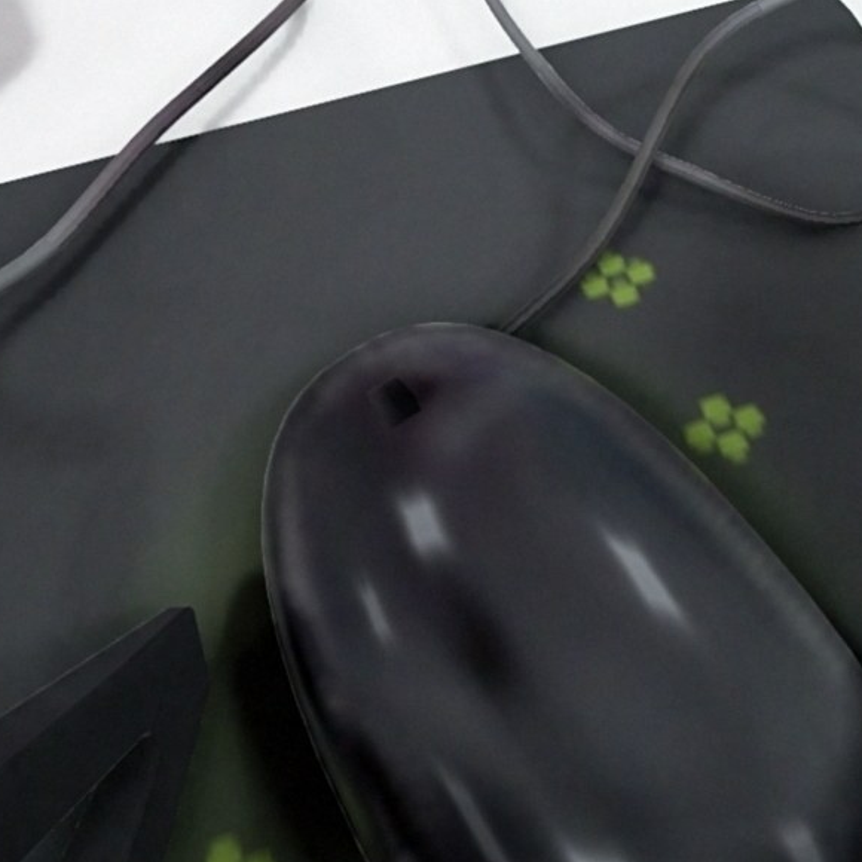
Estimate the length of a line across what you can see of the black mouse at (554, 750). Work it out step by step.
Physical size ≈ 5.5 cm
Endpoints: (359, 849), (824, 616)
Apparent size = sqrt((824 - 359)^2 + (849 - 616)^2) = 520 px
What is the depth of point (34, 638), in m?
0.119
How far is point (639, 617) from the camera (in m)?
0.085
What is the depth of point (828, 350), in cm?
13.5
